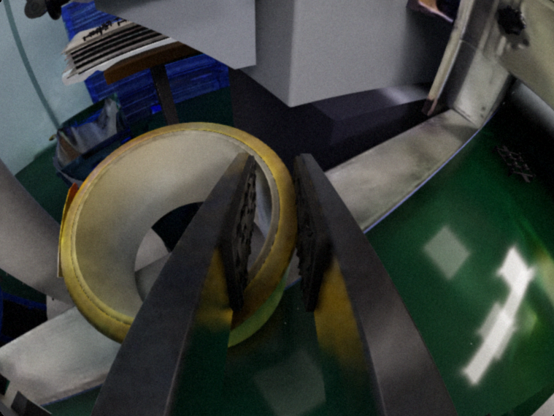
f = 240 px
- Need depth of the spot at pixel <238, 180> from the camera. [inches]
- Close to 2.4 in.
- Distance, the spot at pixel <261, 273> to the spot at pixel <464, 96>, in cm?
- It's about 34.0 cm.
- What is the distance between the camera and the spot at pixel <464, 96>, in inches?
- Maybe 8.7 in.
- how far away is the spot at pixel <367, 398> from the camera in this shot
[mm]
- 18 mm from the camera.
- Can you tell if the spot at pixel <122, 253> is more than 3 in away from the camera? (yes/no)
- yes
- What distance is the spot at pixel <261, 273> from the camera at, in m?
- I'd estimate 0.063 m.
